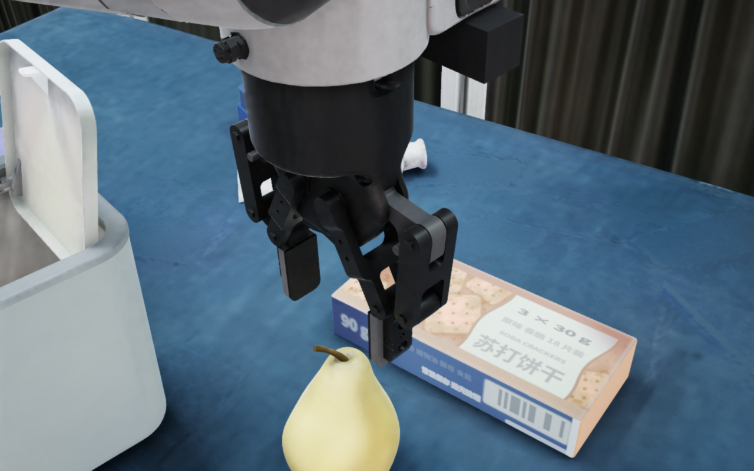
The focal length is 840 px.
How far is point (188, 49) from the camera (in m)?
1.030
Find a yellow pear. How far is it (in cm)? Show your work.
Position in the image: (327, 420)
Edges: (294, 408), (393, 408)
Apparent size = 393 - 294 = 99 px
True size ≈ 6.1 cm
Distance from the camera = focal length × true size / apparent size = 840 × 6.1 / 99 = 51.8 cm
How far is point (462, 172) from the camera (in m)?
0.813
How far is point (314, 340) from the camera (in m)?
0.638
